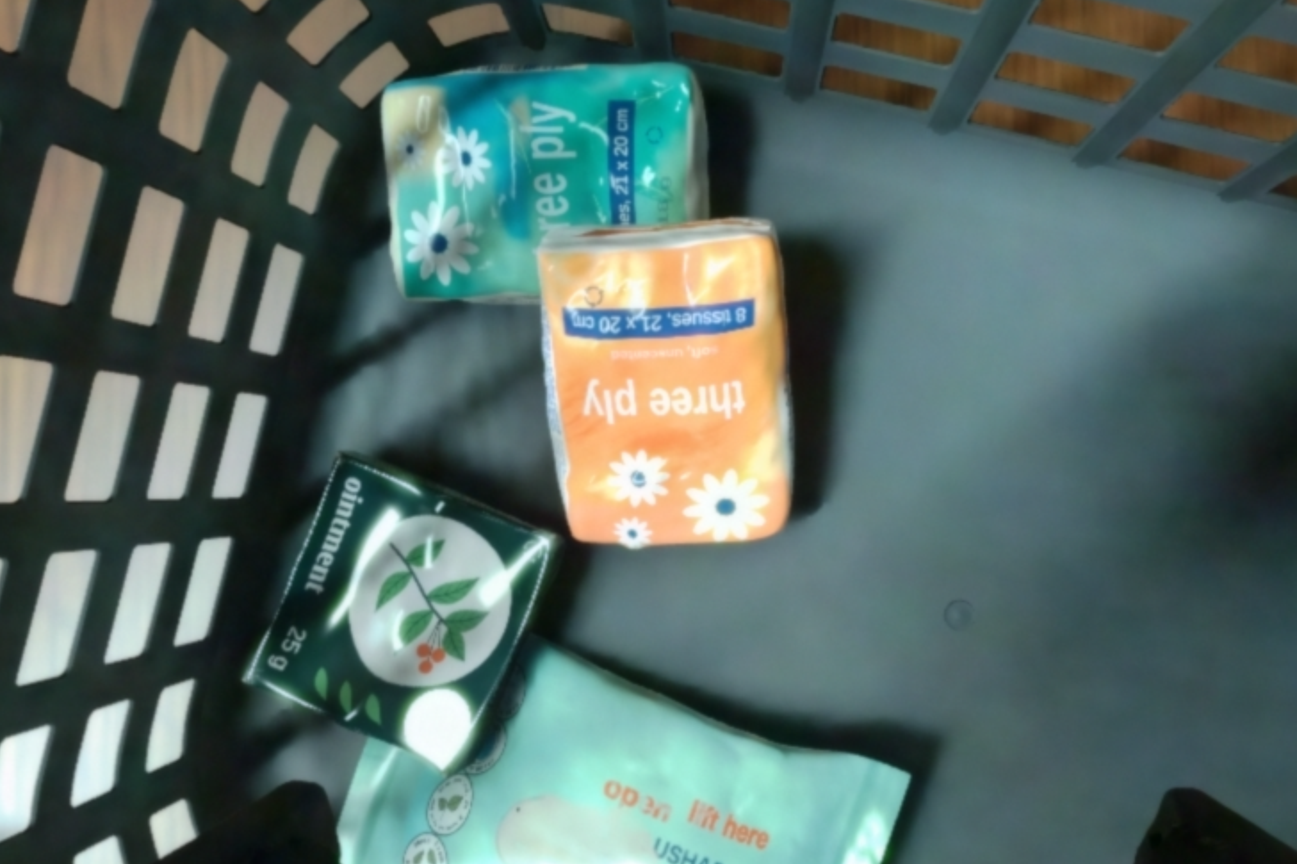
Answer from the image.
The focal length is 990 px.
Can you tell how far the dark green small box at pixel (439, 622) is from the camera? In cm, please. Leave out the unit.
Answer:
23.7
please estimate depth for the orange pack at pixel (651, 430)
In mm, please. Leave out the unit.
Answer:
222
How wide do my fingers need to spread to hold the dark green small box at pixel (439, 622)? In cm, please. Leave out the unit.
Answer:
5.9
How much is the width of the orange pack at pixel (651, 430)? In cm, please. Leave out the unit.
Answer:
5.5
